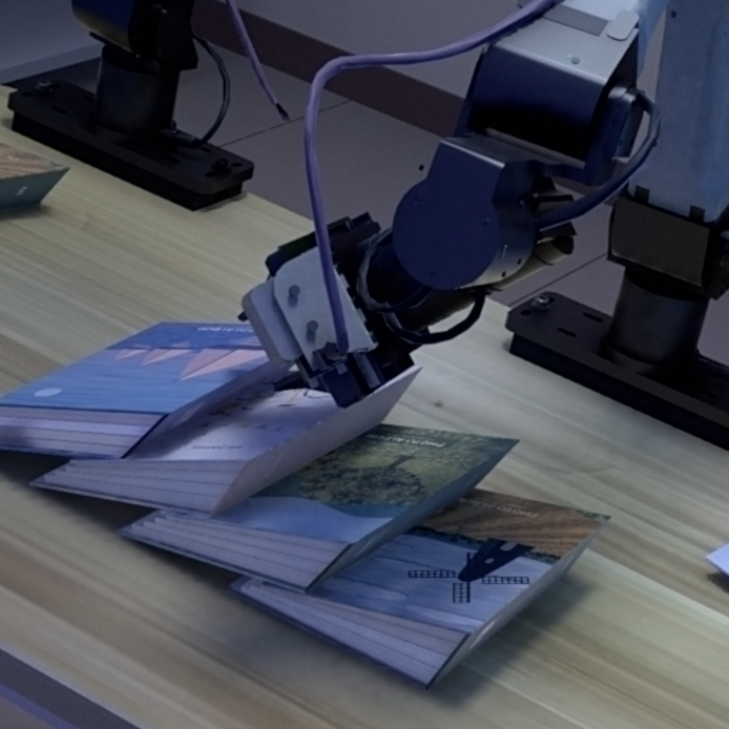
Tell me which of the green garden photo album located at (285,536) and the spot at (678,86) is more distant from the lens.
the spot at (678,86)

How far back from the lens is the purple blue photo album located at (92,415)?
approximately 134 centimetres

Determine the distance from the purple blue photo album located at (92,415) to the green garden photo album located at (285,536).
approximately 14 centimetres

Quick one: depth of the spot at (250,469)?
approximately 130 centimetres

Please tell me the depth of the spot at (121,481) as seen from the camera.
approximately 135 centimetres

